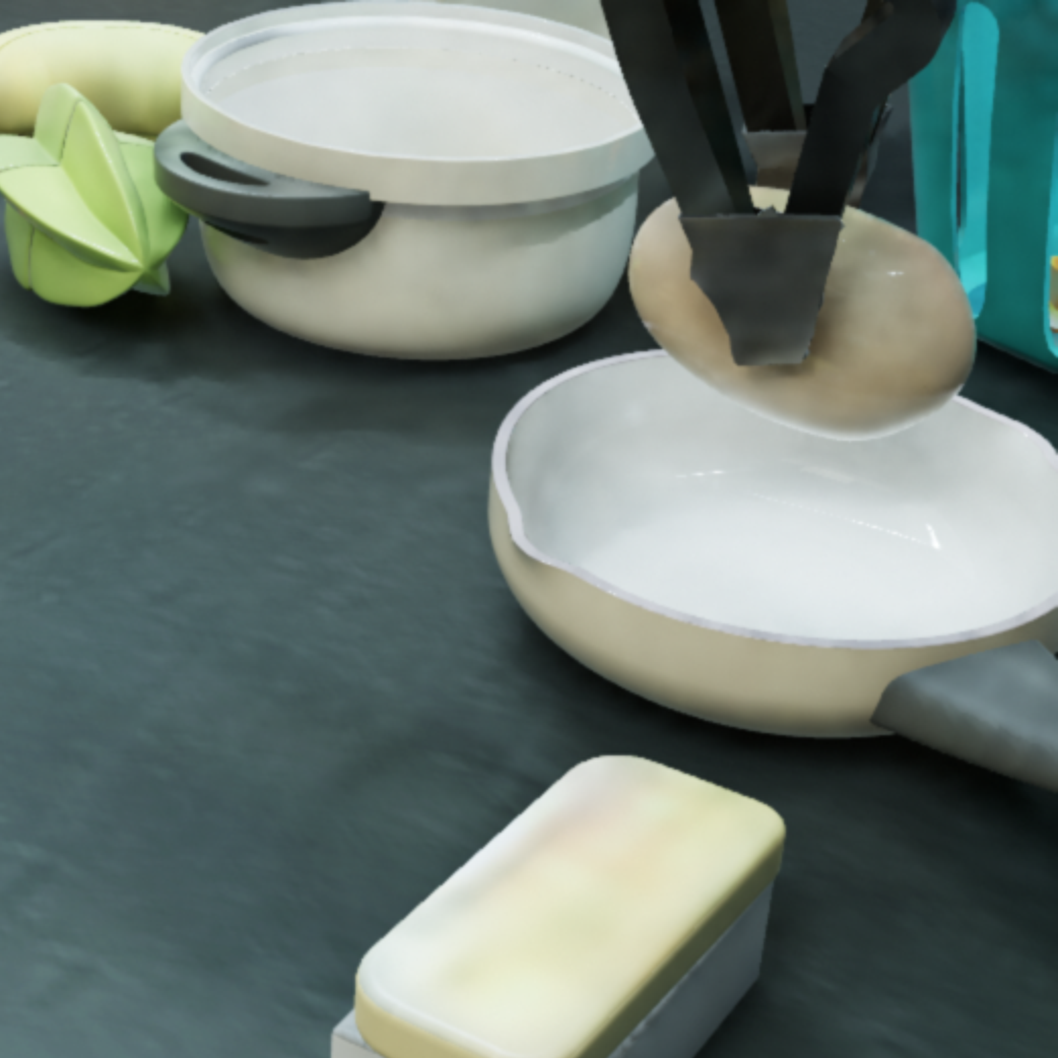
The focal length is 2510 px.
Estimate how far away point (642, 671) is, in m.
0.449
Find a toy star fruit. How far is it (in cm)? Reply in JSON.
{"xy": [9, 147], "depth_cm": 61.5}
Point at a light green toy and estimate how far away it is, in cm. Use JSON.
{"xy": [133, 220], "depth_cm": 57.7}
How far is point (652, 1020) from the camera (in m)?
0.360
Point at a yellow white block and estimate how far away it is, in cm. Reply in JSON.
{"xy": [593, 898], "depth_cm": 36.4}
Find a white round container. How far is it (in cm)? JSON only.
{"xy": [441, 230], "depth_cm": 57.0}
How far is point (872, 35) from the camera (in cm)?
39.3
